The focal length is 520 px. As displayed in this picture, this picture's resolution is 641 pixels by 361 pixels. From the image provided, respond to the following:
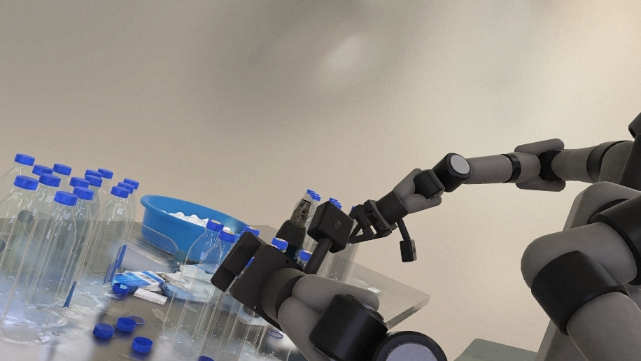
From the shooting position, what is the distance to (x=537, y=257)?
63.3cm

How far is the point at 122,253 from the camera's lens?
993 mm

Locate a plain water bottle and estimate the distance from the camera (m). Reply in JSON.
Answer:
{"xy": [24, 319], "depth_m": 0.691}

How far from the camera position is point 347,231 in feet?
1.88

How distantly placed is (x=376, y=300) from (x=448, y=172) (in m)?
0.60

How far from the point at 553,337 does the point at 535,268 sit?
0.592 feet

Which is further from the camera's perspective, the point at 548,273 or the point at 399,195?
the point at 399,195

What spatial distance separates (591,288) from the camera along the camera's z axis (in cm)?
57.6

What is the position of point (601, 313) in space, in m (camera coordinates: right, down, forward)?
(0.300, 0.142, 0.560)

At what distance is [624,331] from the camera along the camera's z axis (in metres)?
0.54

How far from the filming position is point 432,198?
102.5 cm

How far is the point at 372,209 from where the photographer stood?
1004 mm

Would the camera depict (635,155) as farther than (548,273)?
Yes

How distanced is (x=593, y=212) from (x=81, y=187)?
2.393 ft

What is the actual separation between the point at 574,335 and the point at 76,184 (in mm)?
726

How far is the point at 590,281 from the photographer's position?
58.2 centimetres

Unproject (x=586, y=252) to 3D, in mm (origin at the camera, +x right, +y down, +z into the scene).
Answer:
(312, 85, 613)

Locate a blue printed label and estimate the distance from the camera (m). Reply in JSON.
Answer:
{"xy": [149, 282], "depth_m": 1.060}
